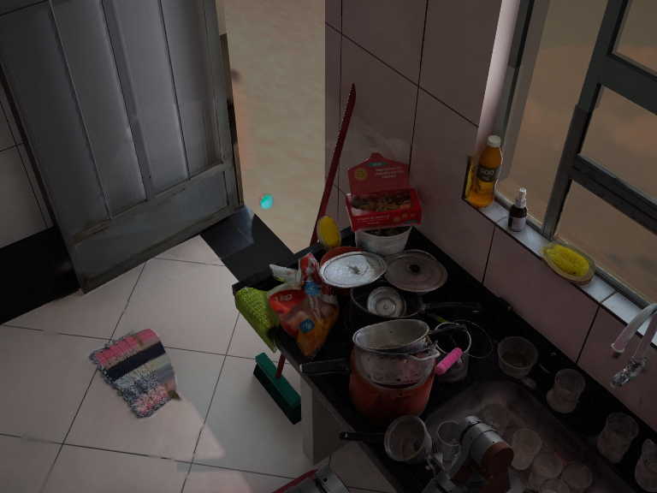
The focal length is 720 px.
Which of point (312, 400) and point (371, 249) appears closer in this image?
point (371, 249)

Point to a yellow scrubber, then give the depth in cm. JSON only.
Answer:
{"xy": [567, 258], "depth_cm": 174.2}

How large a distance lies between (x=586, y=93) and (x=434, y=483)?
34.14 inches

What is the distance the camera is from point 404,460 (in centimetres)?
167.1

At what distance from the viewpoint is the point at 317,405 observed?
2.405 m

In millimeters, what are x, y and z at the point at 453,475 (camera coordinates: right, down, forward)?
(240, 437, 1385)

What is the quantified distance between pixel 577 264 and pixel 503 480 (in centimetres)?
54.3

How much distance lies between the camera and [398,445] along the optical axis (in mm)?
1759

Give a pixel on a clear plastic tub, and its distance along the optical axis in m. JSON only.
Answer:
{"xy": [512, 357], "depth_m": 1.955}

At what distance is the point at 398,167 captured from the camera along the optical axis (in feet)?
6.910

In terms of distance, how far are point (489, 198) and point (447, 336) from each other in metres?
0.379

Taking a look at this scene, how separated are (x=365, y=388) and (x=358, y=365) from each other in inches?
2.17

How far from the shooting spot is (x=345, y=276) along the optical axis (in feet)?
6.680

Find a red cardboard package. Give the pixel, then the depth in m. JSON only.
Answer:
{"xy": [392, 203], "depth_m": 2.096}

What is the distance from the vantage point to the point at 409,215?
2.055m

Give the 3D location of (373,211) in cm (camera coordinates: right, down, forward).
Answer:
(12.7, -9.8, 204.3)

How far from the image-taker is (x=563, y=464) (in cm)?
186.6

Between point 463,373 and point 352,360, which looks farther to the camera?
point 463,373

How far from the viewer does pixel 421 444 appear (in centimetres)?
174.3

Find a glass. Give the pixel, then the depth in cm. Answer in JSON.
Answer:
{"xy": [525, 445], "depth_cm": 185.9}

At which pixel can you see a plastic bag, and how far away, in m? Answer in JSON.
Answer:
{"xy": [309, 305], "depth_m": 1.971}

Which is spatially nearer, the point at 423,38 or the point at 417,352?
the point at 417,352
